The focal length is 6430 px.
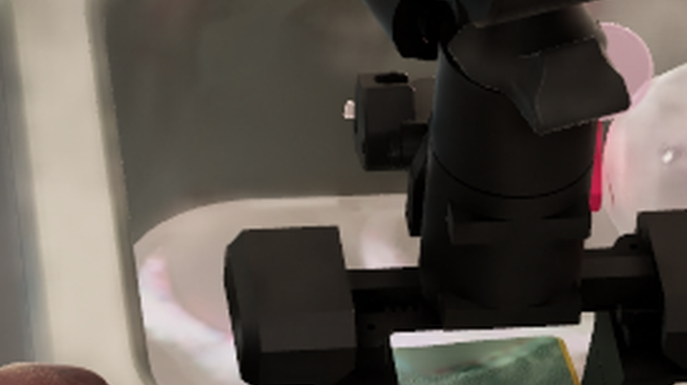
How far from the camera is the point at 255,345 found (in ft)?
7.277

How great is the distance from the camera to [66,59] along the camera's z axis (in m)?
2.374

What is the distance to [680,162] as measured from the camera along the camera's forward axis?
96.12 inches

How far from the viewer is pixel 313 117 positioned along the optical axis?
8.222ft

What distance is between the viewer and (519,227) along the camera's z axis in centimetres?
219.6

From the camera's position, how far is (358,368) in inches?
88.27

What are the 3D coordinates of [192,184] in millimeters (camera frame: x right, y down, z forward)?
(-59, -3, 2511)

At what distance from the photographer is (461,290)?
222.1 cm

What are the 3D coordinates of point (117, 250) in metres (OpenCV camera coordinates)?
(-0.080, 0.021, 2.276)

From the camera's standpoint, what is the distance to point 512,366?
91.77 inches

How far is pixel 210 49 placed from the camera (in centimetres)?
248.1
